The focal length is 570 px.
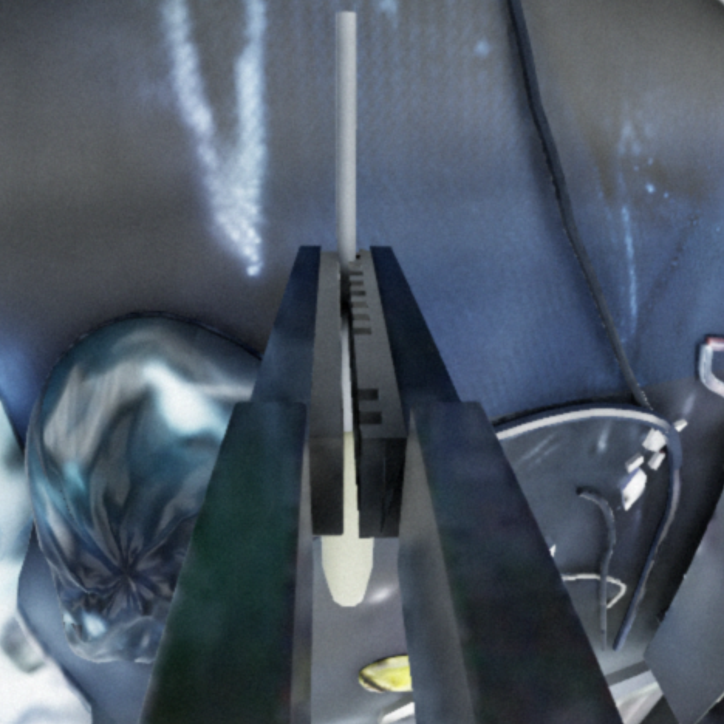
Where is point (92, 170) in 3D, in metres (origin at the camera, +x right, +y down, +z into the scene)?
(-0.068, -0.048, 0.129)

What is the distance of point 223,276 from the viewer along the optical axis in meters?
0.15

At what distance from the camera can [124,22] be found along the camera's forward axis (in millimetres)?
111

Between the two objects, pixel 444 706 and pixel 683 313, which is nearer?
pixel 444 706

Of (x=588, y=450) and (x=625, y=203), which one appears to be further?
(x=588, y=450)

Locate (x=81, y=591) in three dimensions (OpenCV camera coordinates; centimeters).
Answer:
(-10.7, 8.8, 19.0)

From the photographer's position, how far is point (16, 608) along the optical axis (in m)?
0.20

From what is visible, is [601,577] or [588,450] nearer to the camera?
[588,450]

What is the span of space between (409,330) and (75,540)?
0.16 m

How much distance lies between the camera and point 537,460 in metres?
0.21

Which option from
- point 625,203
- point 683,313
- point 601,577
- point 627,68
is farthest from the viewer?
point 601,577

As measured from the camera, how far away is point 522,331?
181 mm

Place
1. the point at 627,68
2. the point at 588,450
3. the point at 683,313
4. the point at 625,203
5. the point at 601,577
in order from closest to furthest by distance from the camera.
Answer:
the point at 627,68 → the point at 625,203 → the point at 683,313 → the point at 588,450 → the point at 601,577

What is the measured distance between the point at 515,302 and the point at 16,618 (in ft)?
0.78

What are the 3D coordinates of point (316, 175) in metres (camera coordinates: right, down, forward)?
(-0.012, -0.048, 0.142)

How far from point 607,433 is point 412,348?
183 millimetres

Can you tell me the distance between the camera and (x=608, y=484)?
23.4 cm

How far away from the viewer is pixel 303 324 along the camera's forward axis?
0.07 meters

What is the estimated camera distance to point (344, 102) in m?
0.08

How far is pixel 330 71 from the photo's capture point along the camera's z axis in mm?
128

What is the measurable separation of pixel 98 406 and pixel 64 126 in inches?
3.03

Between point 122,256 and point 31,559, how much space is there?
5.44 inches

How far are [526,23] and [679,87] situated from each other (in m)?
0.06
